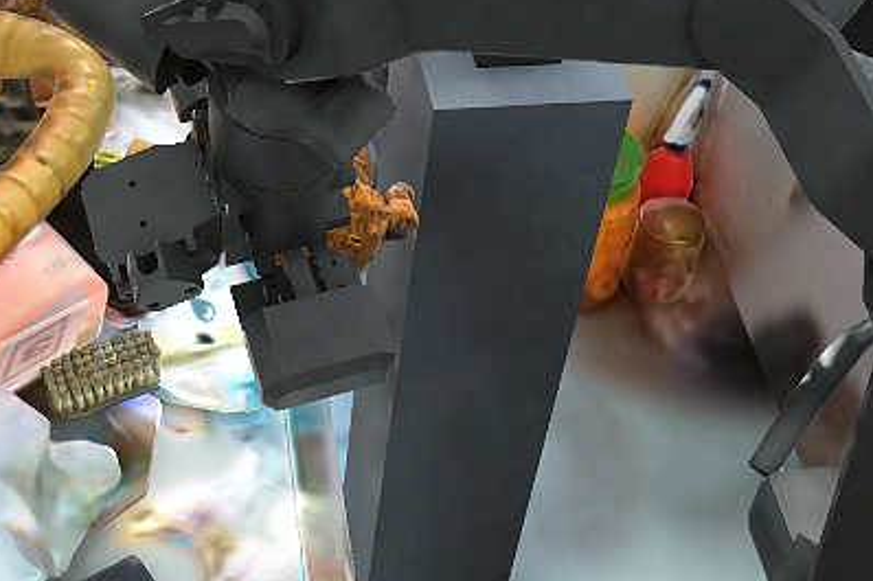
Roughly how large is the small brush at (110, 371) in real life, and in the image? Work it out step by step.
True size ≈ 6.4 cm
Edges: (46, 393), (161, 355)
Size in pixels = √((161 − 46)² + (393 − 355)²) = 121 px
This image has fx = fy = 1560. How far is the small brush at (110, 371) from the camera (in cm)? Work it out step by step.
Distance from the camera = focal length × true size / size in pixels = 1560 × 6.4 / 121 = 82.5 cm
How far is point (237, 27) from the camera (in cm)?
55.1
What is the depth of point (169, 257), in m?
0.66
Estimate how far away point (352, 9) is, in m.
0.54
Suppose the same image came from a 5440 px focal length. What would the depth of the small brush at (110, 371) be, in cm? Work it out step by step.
Distance from the camera = focal length × true size / size in pixels = 5440 × 6.4 / 121 = 287.7 cm
